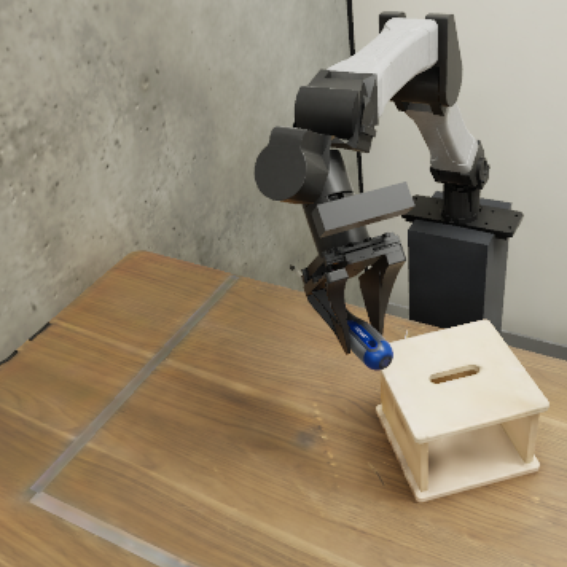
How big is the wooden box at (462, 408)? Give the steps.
Real span ≈ 18.4 cm
Edges: (441, 329), (483, 485)
Apparent span = √((483 − 441)² + (485 − 329)²) = 162 px
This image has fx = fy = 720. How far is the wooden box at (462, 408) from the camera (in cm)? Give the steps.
Depth = focal length × real span ÷ apparent span = 720 × 18.4 ÷ 162 = 81.8 cm
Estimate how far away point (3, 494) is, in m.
0.89
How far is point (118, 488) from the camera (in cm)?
87.9
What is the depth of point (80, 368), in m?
1.06
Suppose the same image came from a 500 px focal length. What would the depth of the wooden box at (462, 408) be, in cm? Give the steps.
Depth = focal length × real span ÷ apparent span = 500 × 18.4 ÷ 162 = 56.8 cm
